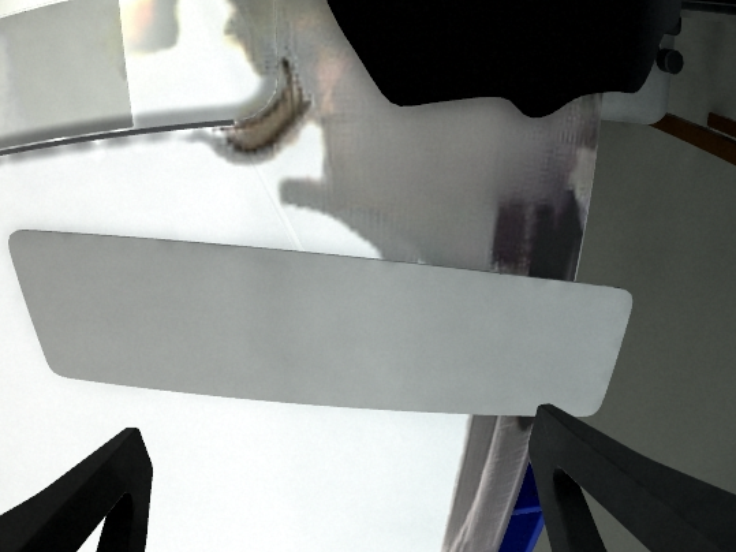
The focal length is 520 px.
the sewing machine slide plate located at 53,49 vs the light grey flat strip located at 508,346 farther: The light grey flat strip.
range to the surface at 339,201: 0.196 metres.
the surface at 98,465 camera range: 0.083 metres.
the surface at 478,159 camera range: 0.193 metres.
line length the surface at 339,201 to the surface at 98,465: 0.135 metres.
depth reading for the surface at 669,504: 0.063 metres.
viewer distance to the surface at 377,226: 0.202 metres.
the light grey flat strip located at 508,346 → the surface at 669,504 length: 0.170 metres.
